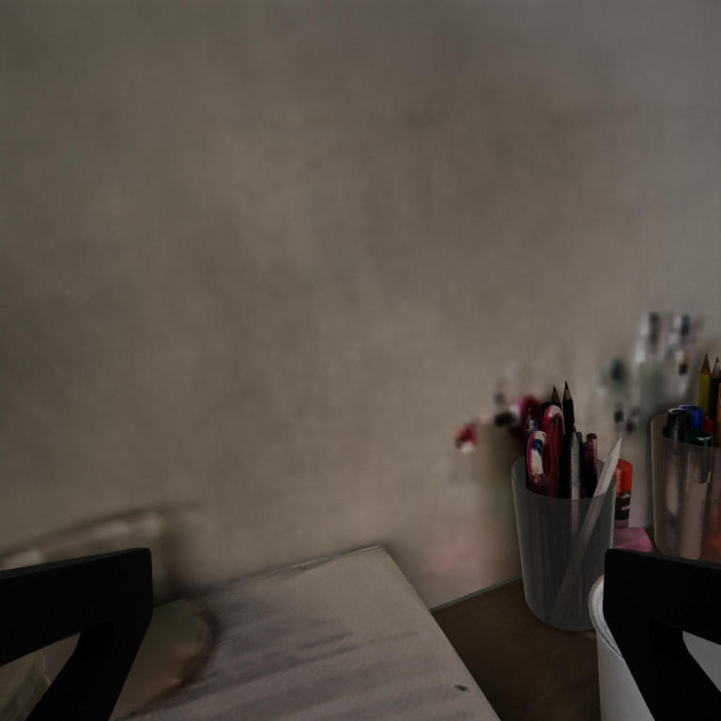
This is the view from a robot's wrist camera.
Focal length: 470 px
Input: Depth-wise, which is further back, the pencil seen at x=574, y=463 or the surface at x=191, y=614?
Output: the pencil seen at x=574, y=463
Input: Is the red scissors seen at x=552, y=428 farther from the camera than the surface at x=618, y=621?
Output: yes
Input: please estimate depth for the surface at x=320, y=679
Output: 244 mm
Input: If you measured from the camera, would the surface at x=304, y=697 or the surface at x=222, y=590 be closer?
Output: the surface at x=304, y=697
